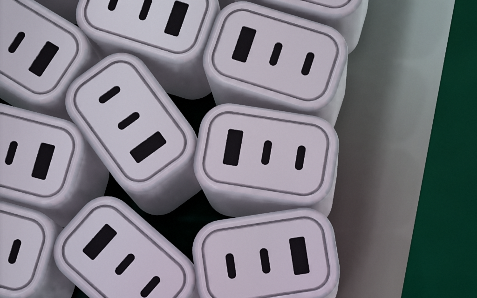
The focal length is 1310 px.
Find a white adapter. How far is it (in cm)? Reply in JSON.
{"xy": [282, 145], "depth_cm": 41.0}
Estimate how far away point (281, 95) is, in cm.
41.3
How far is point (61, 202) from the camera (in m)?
0.412
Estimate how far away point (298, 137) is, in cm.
41.0
